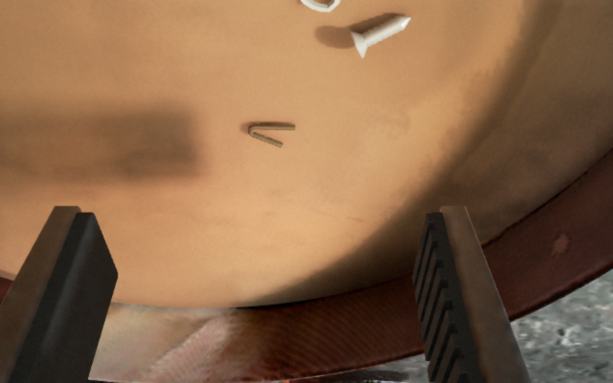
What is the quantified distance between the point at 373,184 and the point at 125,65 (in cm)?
6.8

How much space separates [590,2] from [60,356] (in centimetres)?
11.7

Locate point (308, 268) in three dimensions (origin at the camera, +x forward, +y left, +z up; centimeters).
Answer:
(17.4, -0.1, -2.4)

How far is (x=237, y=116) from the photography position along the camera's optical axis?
0.427 ft

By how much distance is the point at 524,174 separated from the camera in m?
0.14

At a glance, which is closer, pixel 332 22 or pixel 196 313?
pixel 332 22

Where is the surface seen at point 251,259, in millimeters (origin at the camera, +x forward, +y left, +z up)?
(171, 17, -21)

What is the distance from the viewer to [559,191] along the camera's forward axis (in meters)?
0.15

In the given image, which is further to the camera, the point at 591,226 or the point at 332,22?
the point at 591,226

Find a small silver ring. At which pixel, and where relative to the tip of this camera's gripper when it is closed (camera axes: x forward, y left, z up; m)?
[326, 9], offset (-0.007, -0.013, 0.042)

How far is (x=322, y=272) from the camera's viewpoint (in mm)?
176

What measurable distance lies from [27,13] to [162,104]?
0.106 feet

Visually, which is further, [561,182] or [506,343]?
[561,182]

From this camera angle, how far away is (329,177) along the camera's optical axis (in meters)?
0.14

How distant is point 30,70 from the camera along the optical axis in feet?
0.40

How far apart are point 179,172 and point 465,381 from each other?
90 millimetres

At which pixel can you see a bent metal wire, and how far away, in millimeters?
(275,142), 134 millimeters

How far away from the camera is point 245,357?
177 mm

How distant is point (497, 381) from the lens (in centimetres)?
7.9
